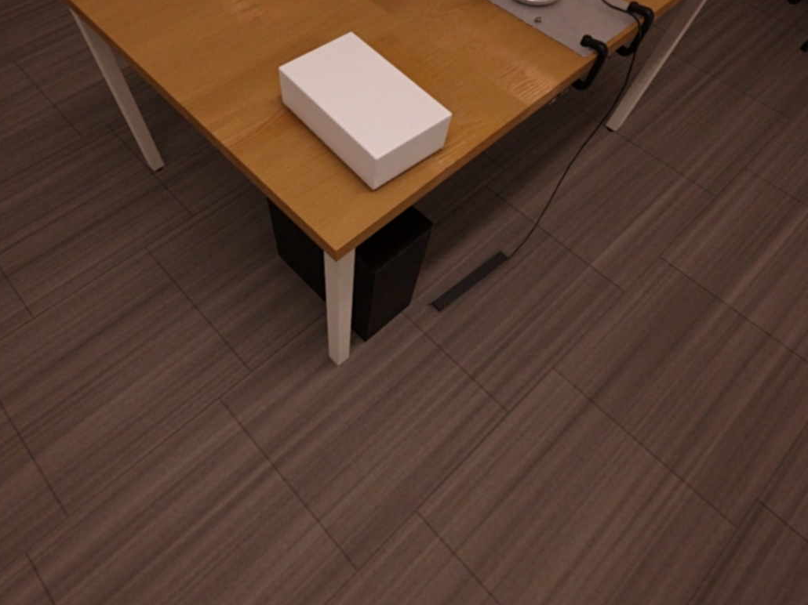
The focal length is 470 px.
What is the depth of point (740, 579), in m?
1.18
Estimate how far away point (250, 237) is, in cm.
162.7
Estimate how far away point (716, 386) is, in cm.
140.6
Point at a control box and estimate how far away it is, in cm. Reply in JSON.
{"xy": [399, 127], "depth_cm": 73.9}
